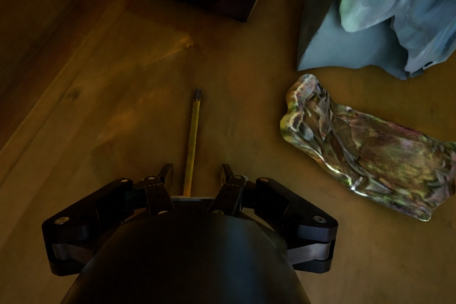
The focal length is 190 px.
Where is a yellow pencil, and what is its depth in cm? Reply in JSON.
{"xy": [190, 146], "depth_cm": 19.2}
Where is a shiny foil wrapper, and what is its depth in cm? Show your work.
Position in the image: (364, 152)
Opposite edges: (349, 189), (382, 118)
Apparent size = √((382 - 349)² + (189 - 118)²) = 78 px
Physical size ≈ 8.3 cm
Distance = focal length · physical size / apparent size = 190 · 8.3 / 78 = 20.2 cm
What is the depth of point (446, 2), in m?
0.18
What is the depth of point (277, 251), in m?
0.05
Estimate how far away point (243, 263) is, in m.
0.04
